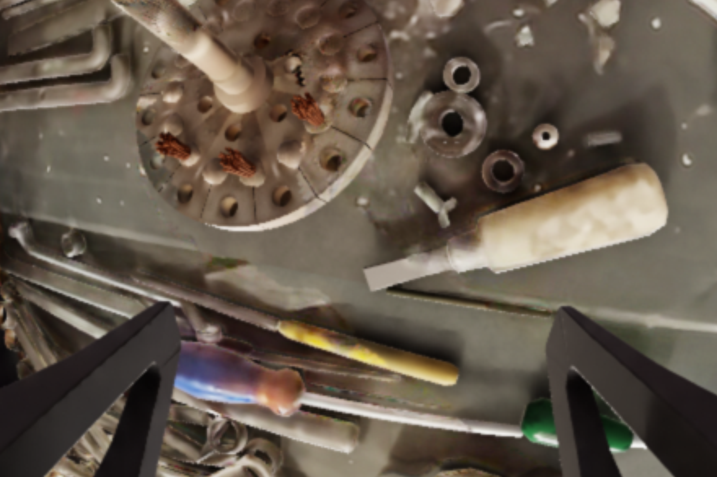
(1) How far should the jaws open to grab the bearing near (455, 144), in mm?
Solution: ~30mm
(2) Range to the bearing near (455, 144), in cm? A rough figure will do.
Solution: ~23cm
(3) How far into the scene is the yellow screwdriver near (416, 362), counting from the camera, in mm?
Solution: ~261mm
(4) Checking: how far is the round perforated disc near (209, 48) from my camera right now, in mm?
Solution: ~187mm
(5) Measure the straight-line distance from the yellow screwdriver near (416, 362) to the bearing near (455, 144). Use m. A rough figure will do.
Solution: ~0.11m
